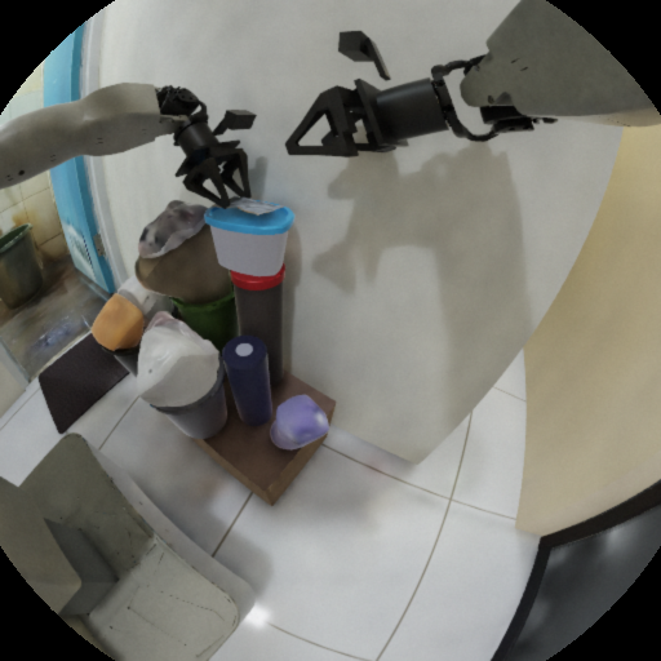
Operator: Q: distance between the white plastic bag @ (x=163, y=371) and the grey rectangular sheet @ (x=247, y=203)? Round it.
Robot: About 0.27 m.
Operator: I'd like the distance from the camera to the container @ (x=247, y=256). Round it.
Robot: About 0.39 m.
Operator: Who's closer to the camera, the grey rectangular sheet @ (x=247, y=203) or the white plastic bag @ (x=163, y=371)?
Robot: The white plastic bag.
Operator: For the log: distance between the dark door mat @ (x=98, y=373) and the container @ (x=247, y=256)? Round it.
Robot: About 0.83 m.
Operator: So how far away from us is the dark door mat @ (x=98, y=373) in this picture? Round it.
Robot: About 0.72 m.
Operator: Let me check the distance from pixel (x=257, y=416) to pixel (x=394, y=258). Round it.
Robot: About 0.38 m.
Operator: Can you tell how far pixel (x=118, y=322) is from the camera? Round it.
Robot: About 0.41 m.
Operator: Estimate depth: pixel (x=293, y=182). Round it.
Robot: About 0.39 m.
